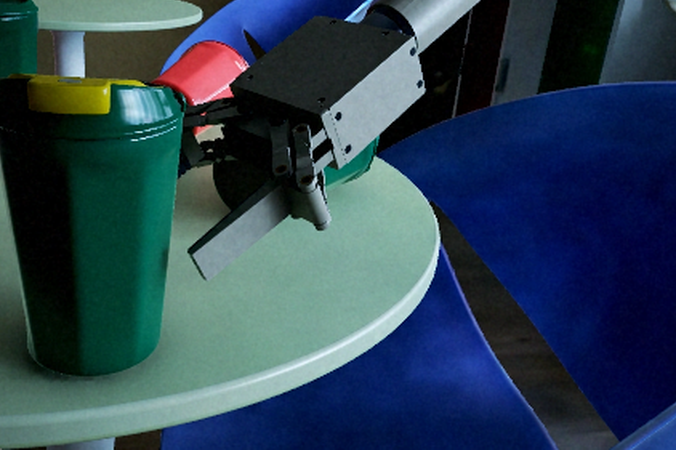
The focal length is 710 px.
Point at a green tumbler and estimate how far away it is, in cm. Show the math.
Position in the image: (63, 247)
Endpoints: (12, 247), (169, 248)
Apparent span = sqrt((169 - 12)^2 + (248 - 247)^2) = 157 px
Physical span: about 7.1 cm
Depth = focal length * physical span / apparent span = 710 * 7.1 / 157 = 32.1 cm
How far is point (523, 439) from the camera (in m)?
0.758
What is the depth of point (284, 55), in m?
0.436
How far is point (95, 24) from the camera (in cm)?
136.7
